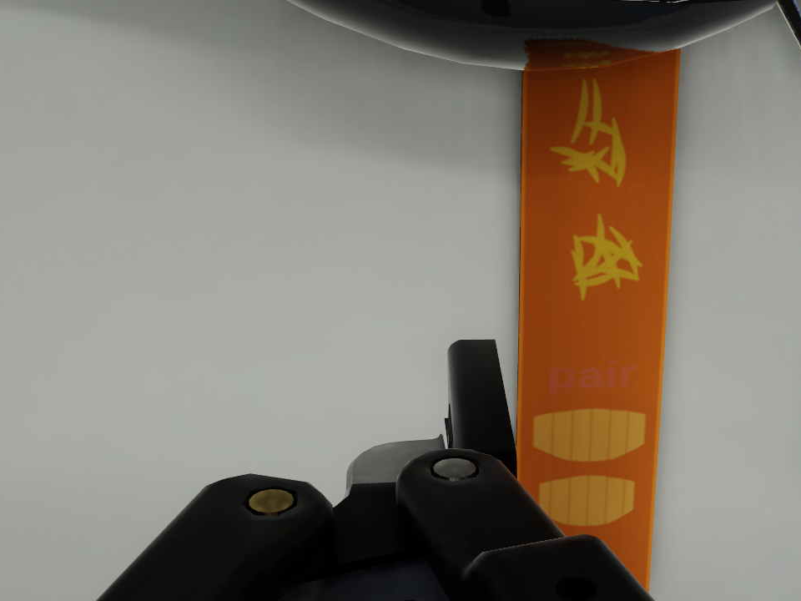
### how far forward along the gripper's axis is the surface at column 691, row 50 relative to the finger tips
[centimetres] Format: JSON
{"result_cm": 5.0}

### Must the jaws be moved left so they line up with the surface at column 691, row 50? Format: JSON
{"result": false}

